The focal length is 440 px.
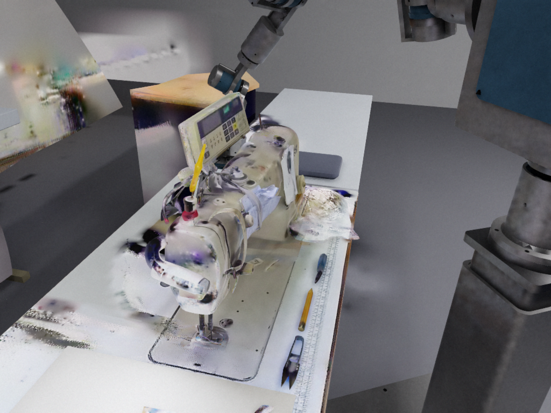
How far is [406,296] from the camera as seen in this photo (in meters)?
2.026

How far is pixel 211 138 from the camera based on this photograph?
0.792 meters

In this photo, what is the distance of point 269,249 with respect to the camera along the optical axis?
3.239 feet

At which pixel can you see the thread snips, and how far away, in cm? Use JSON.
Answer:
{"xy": [292, 373], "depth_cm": 67.4}

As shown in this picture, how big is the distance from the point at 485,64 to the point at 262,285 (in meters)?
0.545

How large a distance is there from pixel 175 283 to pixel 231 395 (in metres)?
0.189

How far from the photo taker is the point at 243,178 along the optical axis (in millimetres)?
744

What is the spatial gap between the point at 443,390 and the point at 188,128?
67.0 cm

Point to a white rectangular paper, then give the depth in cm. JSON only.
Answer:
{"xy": [291, 189], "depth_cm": 93.1}

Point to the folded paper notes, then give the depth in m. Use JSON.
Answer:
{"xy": [263, 194], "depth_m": 0.738}

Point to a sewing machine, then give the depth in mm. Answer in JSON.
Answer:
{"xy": [206, 241], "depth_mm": 603}

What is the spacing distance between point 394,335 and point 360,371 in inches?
10.22

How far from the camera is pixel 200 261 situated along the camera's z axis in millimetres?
624

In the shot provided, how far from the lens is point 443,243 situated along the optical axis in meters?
2.448

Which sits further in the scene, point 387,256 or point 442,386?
point 387,256

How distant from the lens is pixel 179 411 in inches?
23.98

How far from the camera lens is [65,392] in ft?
2.075

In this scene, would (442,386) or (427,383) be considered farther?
(427,383)

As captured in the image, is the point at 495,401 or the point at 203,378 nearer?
the point at 203,378

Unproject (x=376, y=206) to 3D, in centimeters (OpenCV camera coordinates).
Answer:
(65.1, 0.2, 281.9)

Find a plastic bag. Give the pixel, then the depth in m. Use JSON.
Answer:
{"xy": [317, 220], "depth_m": 1.058}

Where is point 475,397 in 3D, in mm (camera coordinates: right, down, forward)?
(338, 323, 737)
